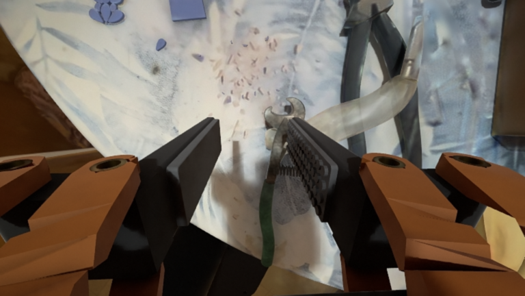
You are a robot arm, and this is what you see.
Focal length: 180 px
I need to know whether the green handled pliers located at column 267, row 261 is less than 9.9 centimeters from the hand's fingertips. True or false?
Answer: False
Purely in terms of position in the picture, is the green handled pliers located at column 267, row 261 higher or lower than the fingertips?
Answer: Lower
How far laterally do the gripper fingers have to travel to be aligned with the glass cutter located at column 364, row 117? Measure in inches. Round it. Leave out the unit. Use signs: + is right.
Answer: 4
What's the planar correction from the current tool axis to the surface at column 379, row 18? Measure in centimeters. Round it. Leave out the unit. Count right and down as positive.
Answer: [11, -8]
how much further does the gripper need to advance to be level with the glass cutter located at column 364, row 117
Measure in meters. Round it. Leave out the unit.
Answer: 0.04
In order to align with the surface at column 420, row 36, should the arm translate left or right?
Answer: right
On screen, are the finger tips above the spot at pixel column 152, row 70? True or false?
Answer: False
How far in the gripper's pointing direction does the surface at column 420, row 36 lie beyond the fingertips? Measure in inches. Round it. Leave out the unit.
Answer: 2
